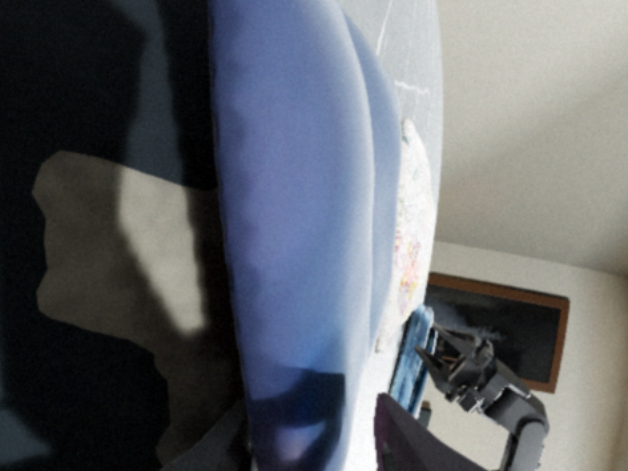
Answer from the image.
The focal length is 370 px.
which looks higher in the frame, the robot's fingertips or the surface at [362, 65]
In the frame, the surface at [362, 65] appears higher than the robot's fingertips.
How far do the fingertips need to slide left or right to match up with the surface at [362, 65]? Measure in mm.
18 mm to the right.
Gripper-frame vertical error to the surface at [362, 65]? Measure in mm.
Move the gripper 100 mm up.
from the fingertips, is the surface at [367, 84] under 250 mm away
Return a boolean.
true
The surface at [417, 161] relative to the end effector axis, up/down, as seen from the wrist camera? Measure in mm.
Approximately 32 mm up.
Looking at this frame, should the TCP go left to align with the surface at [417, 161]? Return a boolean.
false
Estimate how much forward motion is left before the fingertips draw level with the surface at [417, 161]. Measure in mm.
That'd be 371 mm.
